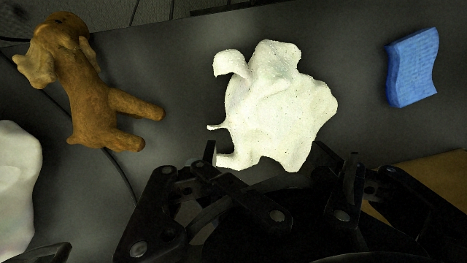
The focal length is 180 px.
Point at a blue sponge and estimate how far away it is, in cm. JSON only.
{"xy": [414, 64], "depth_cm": 29.2}
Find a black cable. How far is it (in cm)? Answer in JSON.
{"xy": [3, 55], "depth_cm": 27.5}
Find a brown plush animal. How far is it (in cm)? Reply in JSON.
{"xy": [58, 33], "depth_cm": 22.3}
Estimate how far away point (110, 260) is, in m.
0.465
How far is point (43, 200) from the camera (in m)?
0.393
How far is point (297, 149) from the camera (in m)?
0.322
